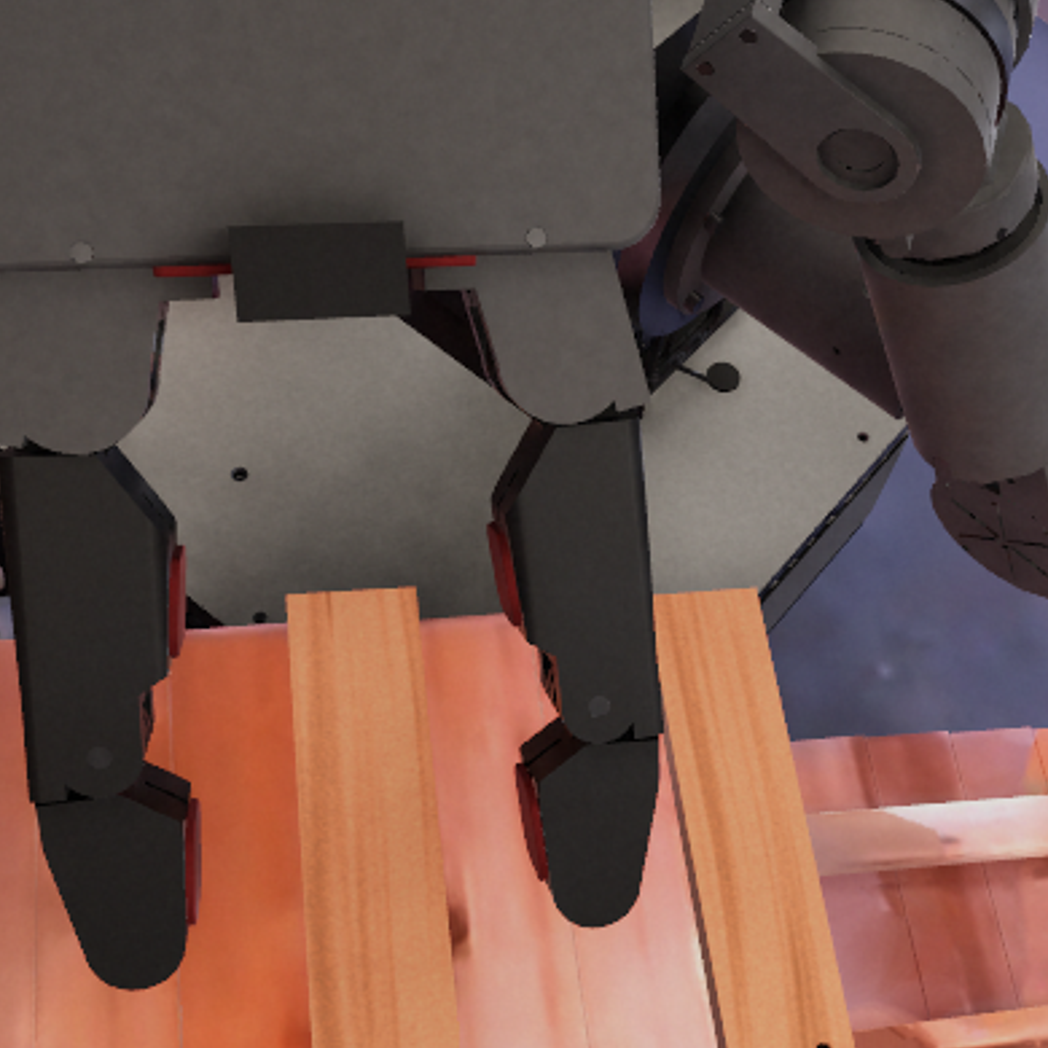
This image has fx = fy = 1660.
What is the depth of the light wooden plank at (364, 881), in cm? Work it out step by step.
Physical size ≈ 4.1 cm
Endpoints: (303, 885), (442, 877)
Apparent size = √((442 - 303)² + (885 - 877)²) = 139 px
Depth = focal length · physical size / apparent size = 1660 · 4.1 / 139 = 49.0 cm
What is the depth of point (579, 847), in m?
0.46
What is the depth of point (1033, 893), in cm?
73.4
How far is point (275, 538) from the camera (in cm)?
120.4
